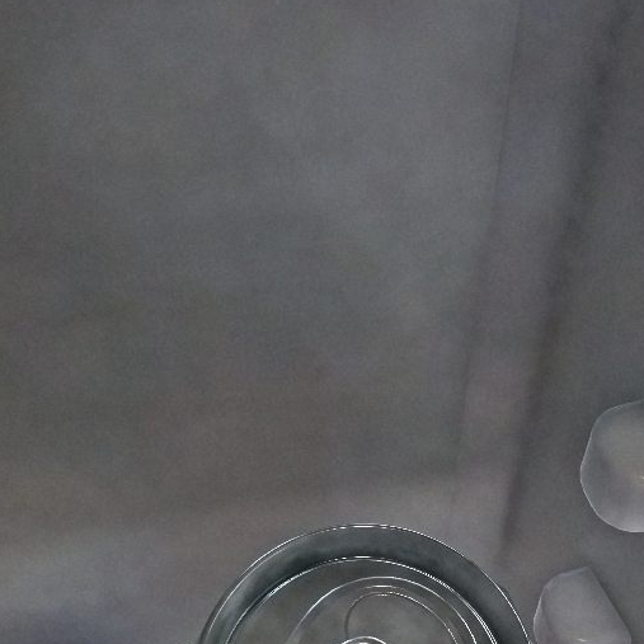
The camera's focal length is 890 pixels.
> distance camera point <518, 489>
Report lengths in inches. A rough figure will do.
10 inches
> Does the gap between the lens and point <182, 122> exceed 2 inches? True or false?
true
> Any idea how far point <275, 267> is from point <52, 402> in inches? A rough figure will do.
2 inches
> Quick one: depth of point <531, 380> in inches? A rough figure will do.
8 inches
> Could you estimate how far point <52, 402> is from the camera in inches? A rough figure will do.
7 inches
